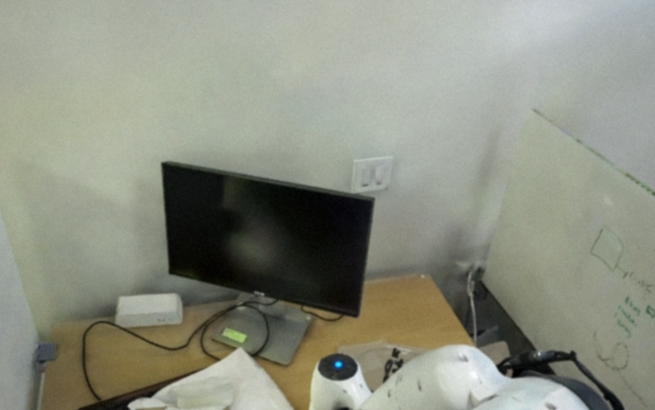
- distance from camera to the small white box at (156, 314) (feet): 5.3
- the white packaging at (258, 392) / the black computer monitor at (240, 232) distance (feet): 1.3
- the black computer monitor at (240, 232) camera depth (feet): 4.8
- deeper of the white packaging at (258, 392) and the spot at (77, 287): spot at (77, 287)
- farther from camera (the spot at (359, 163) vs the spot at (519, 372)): spot at (519, 372)
